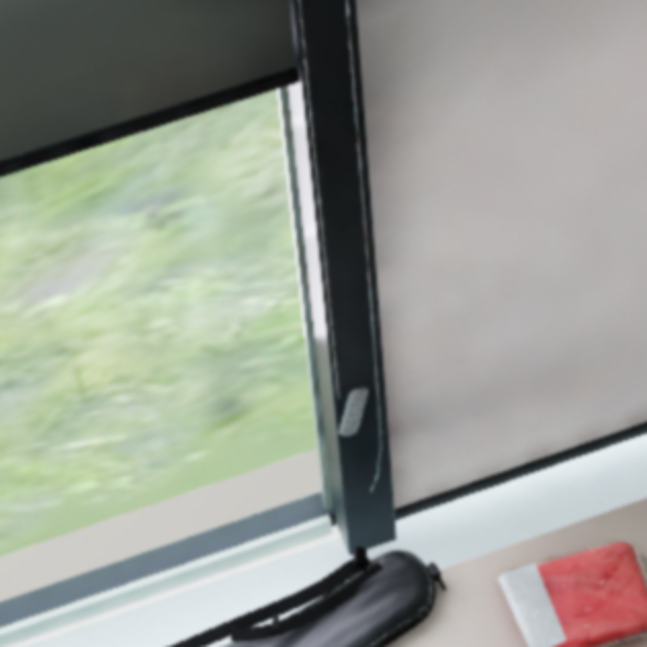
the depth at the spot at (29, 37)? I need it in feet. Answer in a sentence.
The spot at (29, 37) sits 12.1 ft from the camera.

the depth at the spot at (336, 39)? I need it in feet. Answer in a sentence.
The spot at (336, 39) sits 12.6 ft from the camera.

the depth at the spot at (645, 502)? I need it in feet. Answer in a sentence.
The spot at (645, 502) sits 14.7 ft from the camera.

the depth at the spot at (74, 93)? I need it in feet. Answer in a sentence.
The spot at (74, 93) sits 12.4 ft from the camera.

